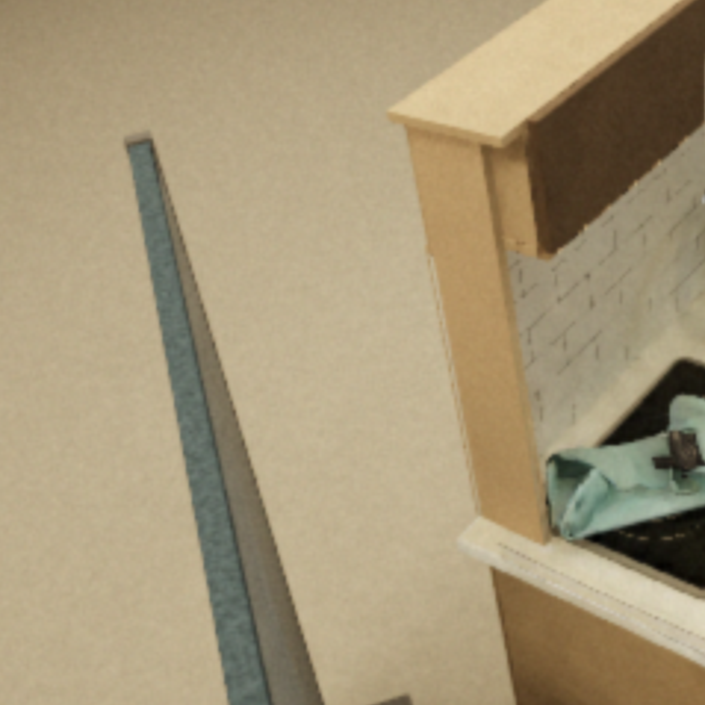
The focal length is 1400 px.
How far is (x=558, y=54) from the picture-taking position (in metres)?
1.075

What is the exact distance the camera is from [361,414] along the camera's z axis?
8.439 feet

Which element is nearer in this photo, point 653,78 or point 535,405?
point 653,78

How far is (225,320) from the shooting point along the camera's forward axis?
291.1cm

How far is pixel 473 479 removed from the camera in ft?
4.206

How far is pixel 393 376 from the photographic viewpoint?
2.646 metres

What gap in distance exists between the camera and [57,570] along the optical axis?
2.395 m

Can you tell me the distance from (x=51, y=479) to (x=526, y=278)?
1546 mm

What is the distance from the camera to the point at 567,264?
129.7cm

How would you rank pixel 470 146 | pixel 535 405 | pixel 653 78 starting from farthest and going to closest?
1. pixel 535 405
2. pixel 653 78
3. pixel 470 146

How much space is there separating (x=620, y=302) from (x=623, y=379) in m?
0.086

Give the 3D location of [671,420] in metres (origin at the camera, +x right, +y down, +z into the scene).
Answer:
(0.302, 0.064, 1.316)

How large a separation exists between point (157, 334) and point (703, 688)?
186.0 cm

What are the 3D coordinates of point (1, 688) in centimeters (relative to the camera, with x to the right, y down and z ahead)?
(-53.4, 51.2, 220.5)

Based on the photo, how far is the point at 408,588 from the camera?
2.200 m

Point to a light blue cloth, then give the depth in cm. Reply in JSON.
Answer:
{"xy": [617, 485], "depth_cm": 126.9}

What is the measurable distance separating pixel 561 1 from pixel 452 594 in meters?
1.215
